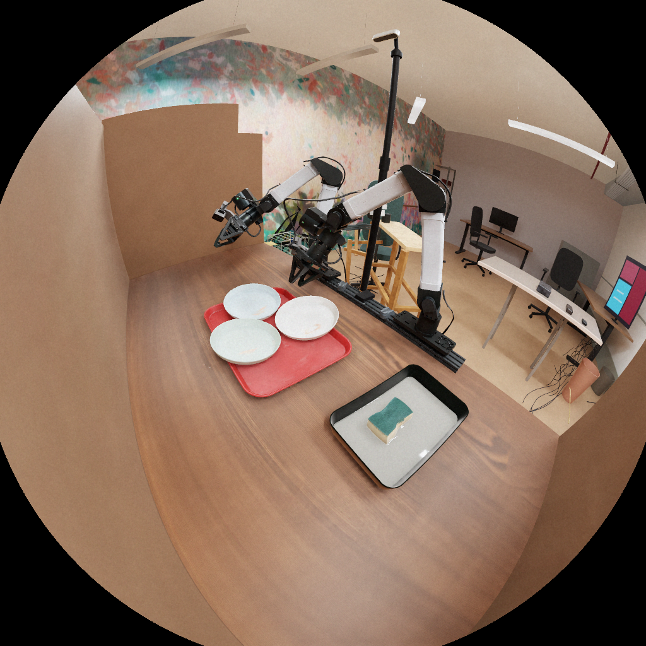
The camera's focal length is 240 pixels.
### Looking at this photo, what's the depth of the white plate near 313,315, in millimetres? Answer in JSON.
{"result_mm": 700}

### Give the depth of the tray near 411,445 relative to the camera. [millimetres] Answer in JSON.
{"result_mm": 399}

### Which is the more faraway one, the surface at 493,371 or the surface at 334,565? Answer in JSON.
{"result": "surface at 493,371"}

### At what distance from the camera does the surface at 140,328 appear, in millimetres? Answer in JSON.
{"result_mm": 617}

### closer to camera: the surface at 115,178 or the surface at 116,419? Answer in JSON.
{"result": "surface at 116,419"}

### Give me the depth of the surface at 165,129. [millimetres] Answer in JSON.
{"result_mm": 640}

